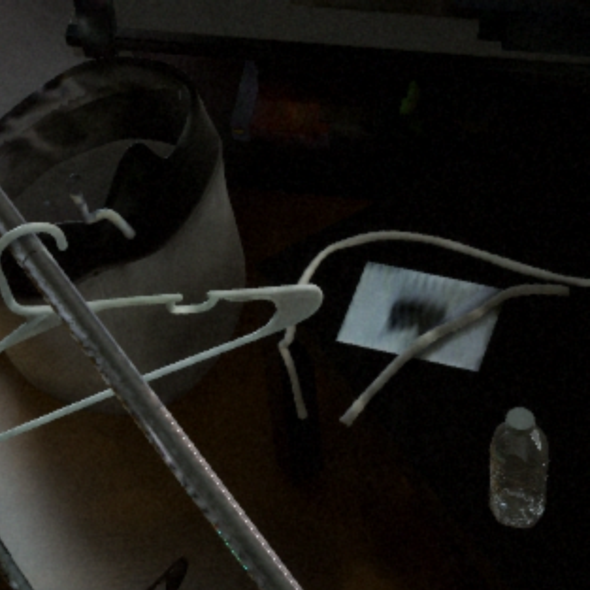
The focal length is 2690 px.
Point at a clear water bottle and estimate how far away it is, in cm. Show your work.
Pixel: (515, 453)
Edges: (490, 475), (546, 475)
Apparent span = 546 − 490 = 56 px
True span ≈ 6.3 cm
Depth = focal length × true span ÷ apparent span = 2690 × 6.3 ÷ 56 = 302.6 cm
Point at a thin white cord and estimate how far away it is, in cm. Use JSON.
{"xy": [453, 245], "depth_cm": 335.9}
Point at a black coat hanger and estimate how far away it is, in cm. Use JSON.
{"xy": [168, 575], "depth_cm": 286.6}
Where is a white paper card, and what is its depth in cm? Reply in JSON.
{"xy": [421, 298], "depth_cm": 333.0}
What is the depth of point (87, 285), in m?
3.578
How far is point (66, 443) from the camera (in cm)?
380.3
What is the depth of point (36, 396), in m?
3.857
